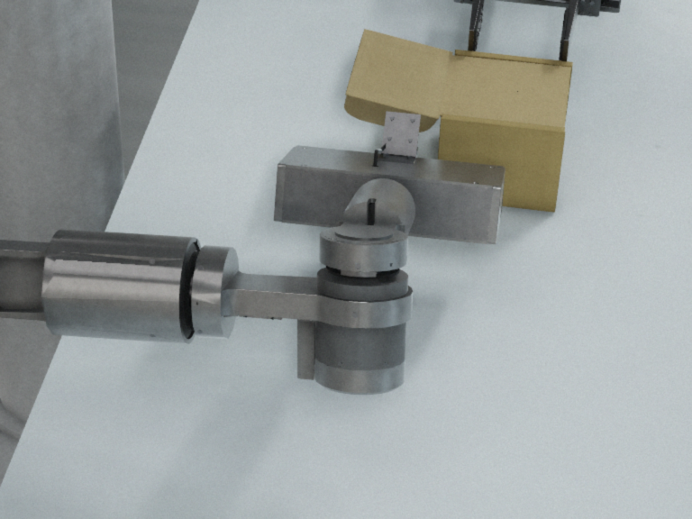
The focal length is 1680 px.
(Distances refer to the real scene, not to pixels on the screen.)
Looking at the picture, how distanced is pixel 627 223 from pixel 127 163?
1466mm

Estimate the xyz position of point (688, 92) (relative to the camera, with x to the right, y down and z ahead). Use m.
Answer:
(0.313, -0.152, 1.534)

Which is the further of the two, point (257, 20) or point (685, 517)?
point (257, 20)

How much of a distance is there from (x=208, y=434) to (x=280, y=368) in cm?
8.5

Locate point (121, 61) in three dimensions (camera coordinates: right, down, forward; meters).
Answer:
(-0.394, -0.347, 2.951)

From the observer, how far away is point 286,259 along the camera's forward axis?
4.393 ft

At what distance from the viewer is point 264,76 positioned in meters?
1.539

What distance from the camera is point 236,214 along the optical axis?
1.382 m

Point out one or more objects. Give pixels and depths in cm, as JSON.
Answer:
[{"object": "brown cardboard box", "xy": [524, 130], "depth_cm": 134.5}]

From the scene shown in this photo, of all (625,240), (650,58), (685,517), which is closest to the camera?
(685,517)

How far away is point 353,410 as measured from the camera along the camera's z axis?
121.2 centimetres

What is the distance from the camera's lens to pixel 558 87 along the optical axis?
1.389 metres

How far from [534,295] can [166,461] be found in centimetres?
32.7

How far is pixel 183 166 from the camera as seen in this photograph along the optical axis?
1.431 metres

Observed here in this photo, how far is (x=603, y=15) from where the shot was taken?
1.633m

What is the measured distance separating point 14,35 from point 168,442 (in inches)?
19.99

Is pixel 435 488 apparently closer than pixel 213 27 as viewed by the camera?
Yes

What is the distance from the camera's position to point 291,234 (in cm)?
136.4
